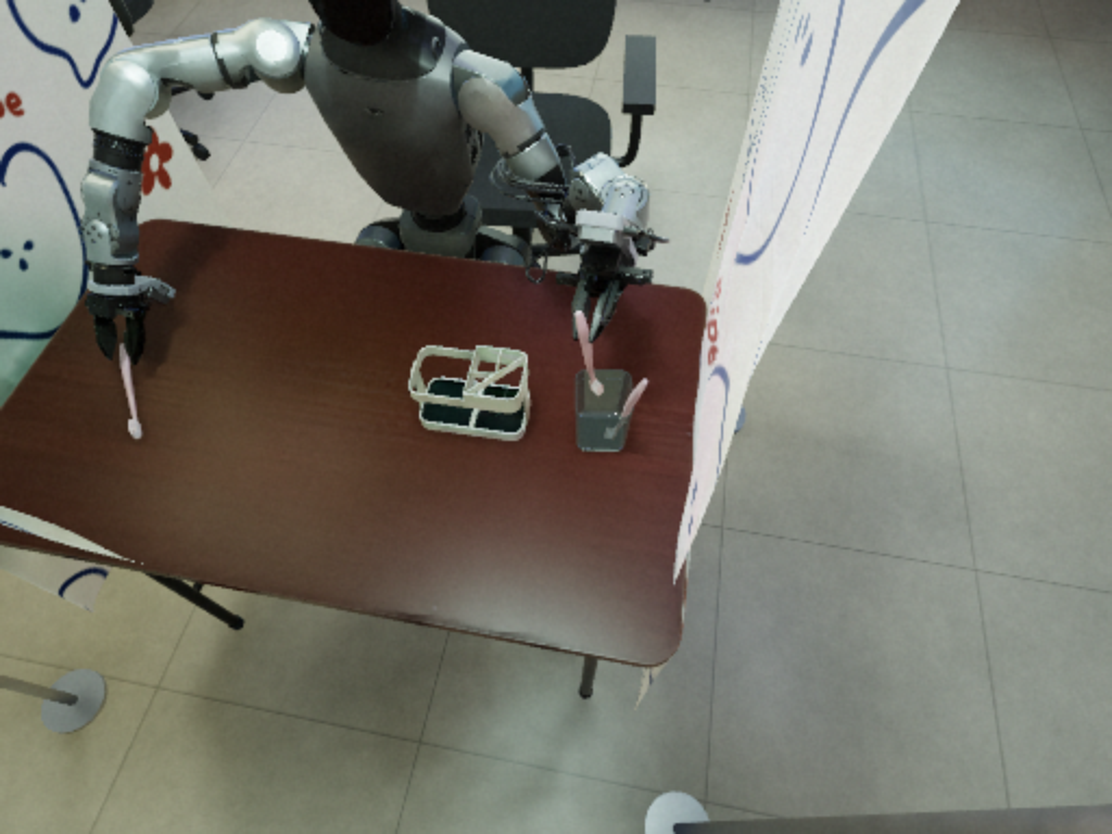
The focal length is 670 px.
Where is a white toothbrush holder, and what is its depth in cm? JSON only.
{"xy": [485, 407], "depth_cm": 88.3}
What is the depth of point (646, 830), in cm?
133.0
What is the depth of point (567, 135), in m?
1.715
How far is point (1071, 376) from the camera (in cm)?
189.9
